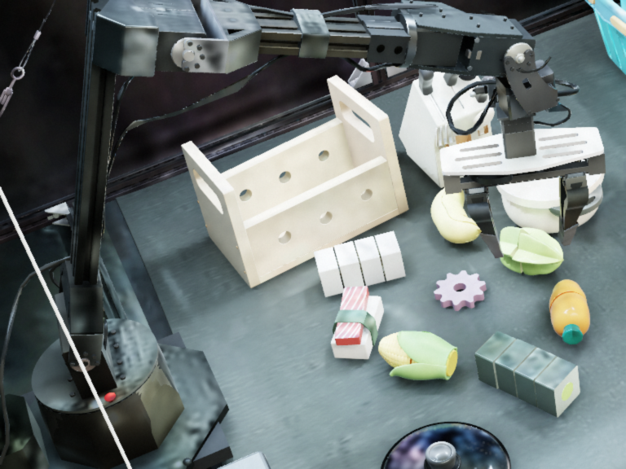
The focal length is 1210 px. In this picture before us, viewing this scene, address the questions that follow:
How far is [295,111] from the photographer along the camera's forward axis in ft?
5.21

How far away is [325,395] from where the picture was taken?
119.1 cm

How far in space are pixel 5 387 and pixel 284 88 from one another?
1.757 ft

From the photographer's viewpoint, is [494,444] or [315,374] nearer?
[494,444]

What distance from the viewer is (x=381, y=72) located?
158.9cm

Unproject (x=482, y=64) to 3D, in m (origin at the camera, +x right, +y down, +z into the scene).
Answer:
(0.147, -0.147, 1.046)

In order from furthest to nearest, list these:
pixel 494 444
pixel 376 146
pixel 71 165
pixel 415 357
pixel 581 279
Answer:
1. pixel 71 165
2. pixel 376 146
3. pixel 581 279
4. pixel 415 357
5. pixel 494 444

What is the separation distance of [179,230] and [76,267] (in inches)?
16.20

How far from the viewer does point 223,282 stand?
53.67 inches

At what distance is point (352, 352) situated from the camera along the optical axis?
1.22 m

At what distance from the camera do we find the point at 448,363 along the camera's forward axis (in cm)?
115.2

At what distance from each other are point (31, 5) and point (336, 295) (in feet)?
1.60

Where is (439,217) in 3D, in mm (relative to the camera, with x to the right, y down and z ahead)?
(139, -18, 1327)

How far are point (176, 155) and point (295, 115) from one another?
163 millimetres

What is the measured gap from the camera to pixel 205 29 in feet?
3.29

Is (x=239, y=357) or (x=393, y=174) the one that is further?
(x=393, y=174)

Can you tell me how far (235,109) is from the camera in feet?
5.14

